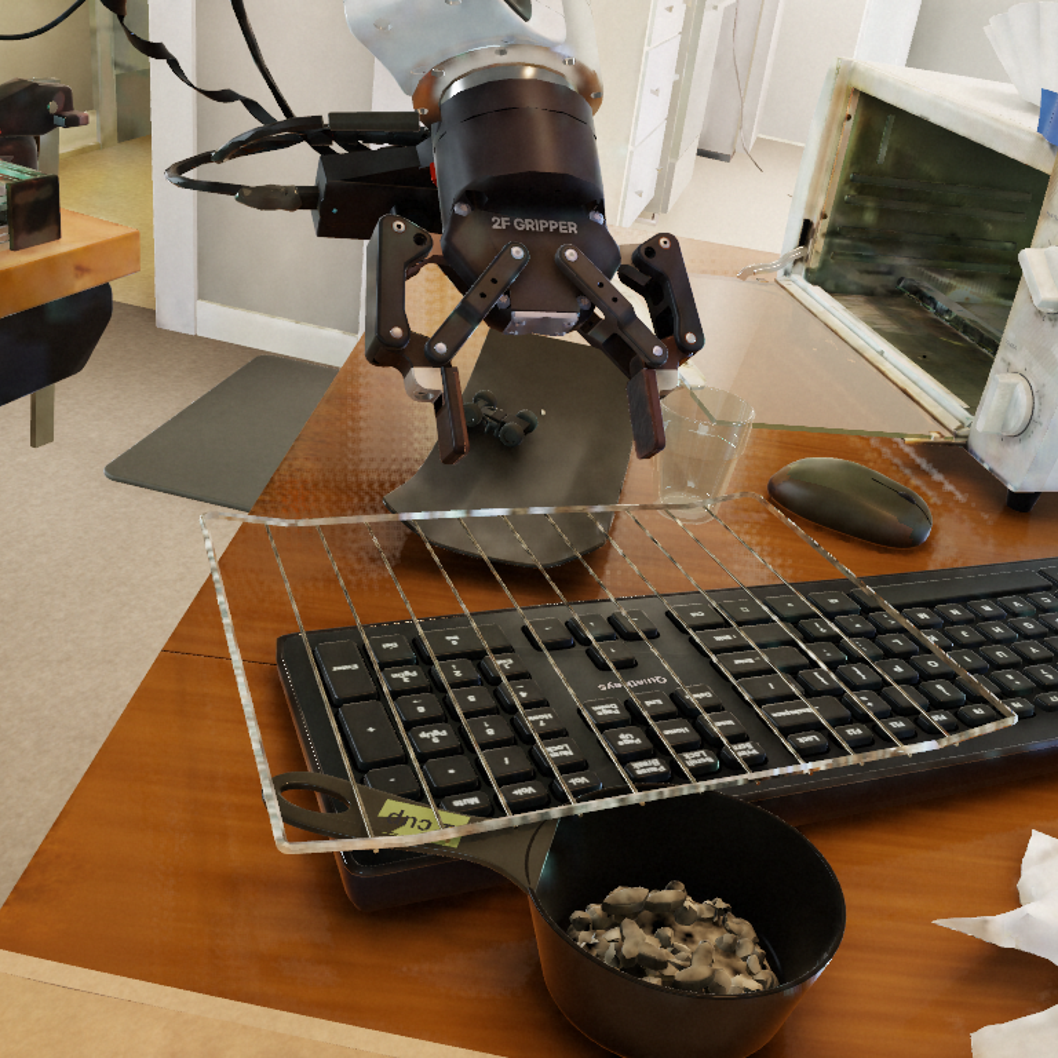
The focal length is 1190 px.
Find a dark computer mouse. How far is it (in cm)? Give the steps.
Position in the image: (868, 495)
Edges: (775, 473), (932, 526)
Apparent span = sqrt((932 - 775)^2 + (526 - 473)^2) = 166 px
Real span: about 9.0 cm
Depth = focal length * real span / apparent span = 1190 * 9.0 / 166 = 64.5 cm
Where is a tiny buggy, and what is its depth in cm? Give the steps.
Position in the image: (485, 398)
Edges: (466, 402), (528, 433)
Apparent span = sqrt((528 - 466)^2 + (433 - 402)^2) = 69 px
Real span: about 3.7 cm
Depth = focal length * real span / apparent span = 1190 * 3.7 / 69 = 63.8 cm
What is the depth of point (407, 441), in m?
0.646
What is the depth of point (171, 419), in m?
2.268
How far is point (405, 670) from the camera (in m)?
0.435
